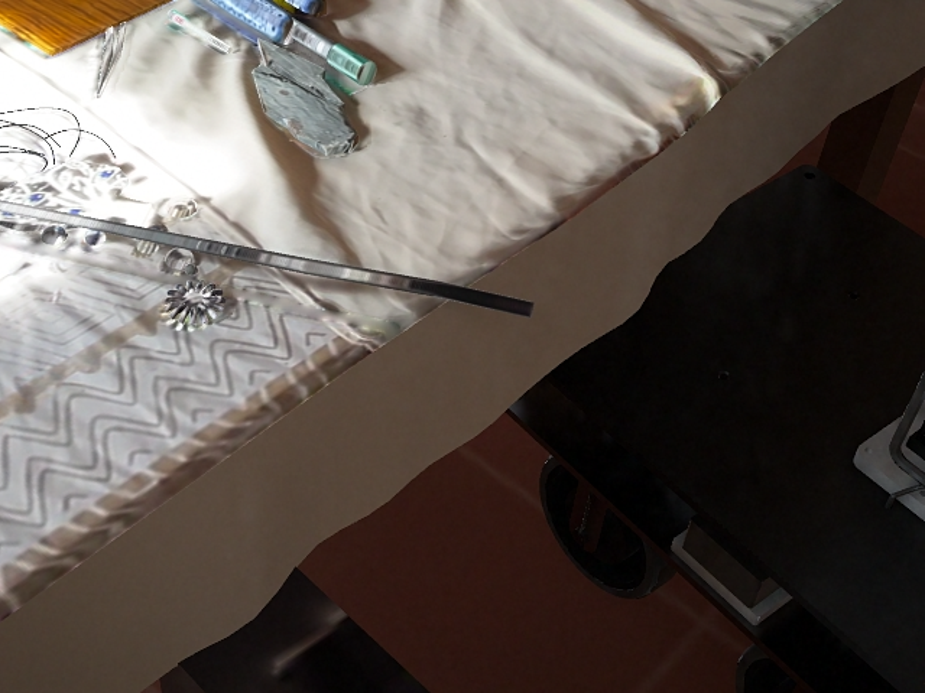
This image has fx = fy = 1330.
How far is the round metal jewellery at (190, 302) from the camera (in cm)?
72.9
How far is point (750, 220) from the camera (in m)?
1.444
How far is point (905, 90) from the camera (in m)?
1.505
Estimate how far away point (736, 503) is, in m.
1.171
